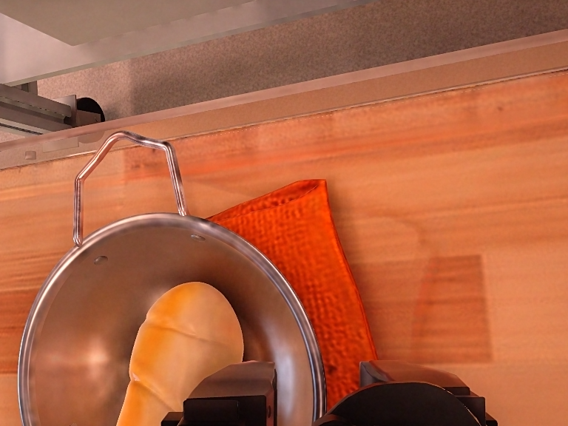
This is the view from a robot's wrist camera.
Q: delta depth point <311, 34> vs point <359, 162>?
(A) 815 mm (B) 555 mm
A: B
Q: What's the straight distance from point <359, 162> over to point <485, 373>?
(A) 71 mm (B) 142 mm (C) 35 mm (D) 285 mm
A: A
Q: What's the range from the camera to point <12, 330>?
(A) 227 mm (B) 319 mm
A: A
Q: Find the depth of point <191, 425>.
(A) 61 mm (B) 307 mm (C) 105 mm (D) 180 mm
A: C
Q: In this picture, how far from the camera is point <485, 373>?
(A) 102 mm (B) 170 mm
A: B
